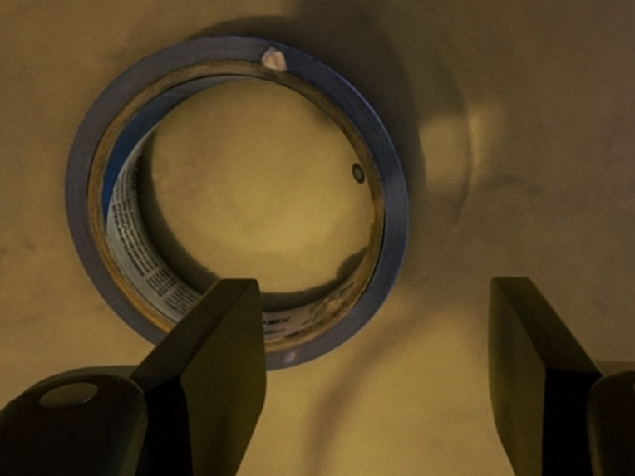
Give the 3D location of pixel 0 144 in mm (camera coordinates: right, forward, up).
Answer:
(-97, 197, 29)

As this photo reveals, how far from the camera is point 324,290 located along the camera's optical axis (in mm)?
195

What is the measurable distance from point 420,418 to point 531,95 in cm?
11.4

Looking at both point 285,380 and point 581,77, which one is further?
point 285,380

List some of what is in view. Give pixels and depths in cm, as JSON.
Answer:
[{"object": "blue tape roll", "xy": [151, 284], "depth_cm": 18.4}]

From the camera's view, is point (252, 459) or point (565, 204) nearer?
point (565, 204)

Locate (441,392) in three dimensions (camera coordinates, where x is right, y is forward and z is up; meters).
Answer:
(0.043, 0.198, -0.054)

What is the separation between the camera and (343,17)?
0.570 feet

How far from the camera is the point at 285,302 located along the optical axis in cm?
19.8

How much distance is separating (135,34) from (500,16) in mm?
108

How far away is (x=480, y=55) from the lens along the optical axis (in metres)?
0.171

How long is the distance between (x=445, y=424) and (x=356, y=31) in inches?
5.27

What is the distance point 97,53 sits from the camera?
0.611 ft

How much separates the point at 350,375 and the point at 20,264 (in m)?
0.115

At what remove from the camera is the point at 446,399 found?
199 mm

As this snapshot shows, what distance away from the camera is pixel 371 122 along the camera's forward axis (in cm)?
15.5

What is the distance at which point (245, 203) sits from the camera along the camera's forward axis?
0.628 feet

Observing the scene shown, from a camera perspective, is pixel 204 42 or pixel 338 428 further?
pixel 338 428
